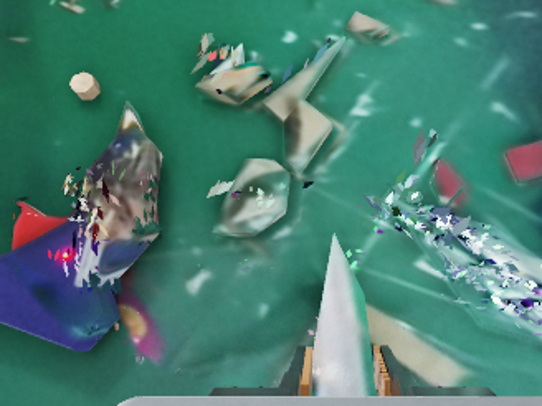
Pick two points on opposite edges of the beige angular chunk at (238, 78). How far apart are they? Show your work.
Actual size ≈ 3.4 cm
Opposite edges: (215, 98), (257, 62)
Size in pixels = sqrt((257 - 215)^2 + (98 - 62)^2) = 55 px
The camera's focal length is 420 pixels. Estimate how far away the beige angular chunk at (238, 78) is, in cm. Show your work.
Distance = focal length * actual size / size in pixels = 420 * 3.4 / 55 = 26.0 cm
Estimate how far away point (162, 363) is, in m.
0.218
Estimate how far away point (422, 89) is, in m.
0.262
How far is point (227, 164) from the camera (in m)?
0.249
